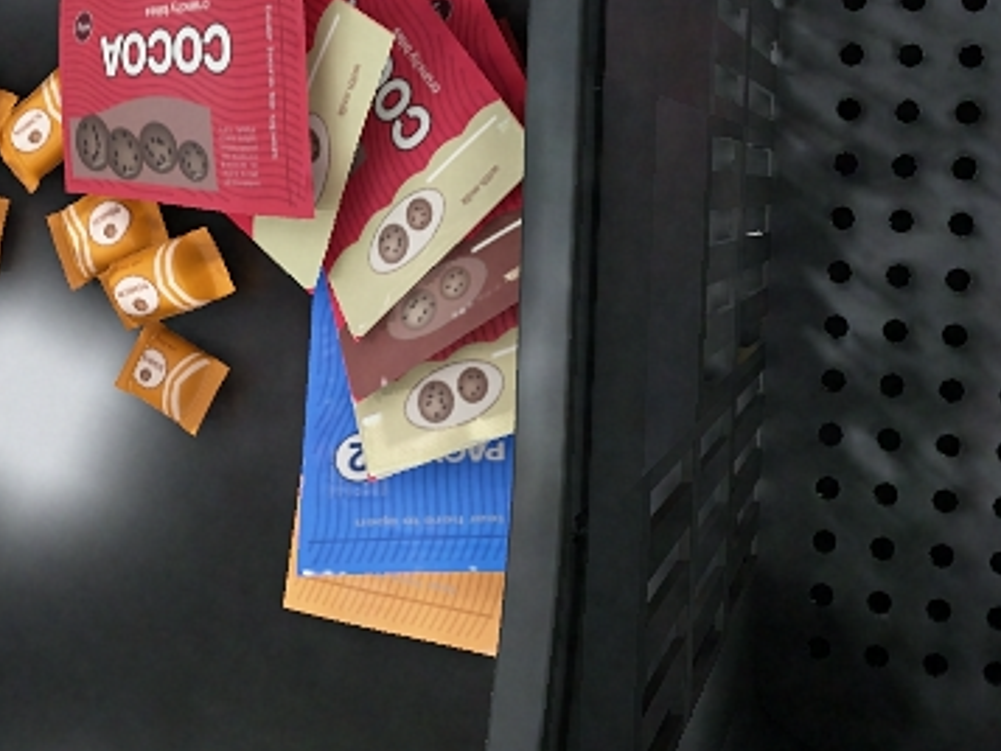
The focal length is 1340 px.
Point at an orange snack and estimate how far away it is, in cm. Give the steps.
Location: (164, 360)
Endpoints: (153, 406), (191, 344)
Size in the image = √((191 − 153)² + (406 − 344)²) = 73 px
Physical size ≈ 3.1 cm
Depth = focal length × physical size ÷ size in the image = 1340 × 3.1 ÷ 73 = 56.9 cm
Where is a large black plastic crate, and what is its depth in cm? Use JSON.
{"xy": [635, 578], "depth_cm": 28.6}
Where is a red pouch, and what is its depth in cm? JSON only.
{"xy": [211, 37], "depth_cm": 53.3}
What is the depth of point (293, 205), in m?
0.506
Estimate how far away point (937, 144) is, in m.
0.494
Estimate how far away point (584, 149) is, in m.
0.241
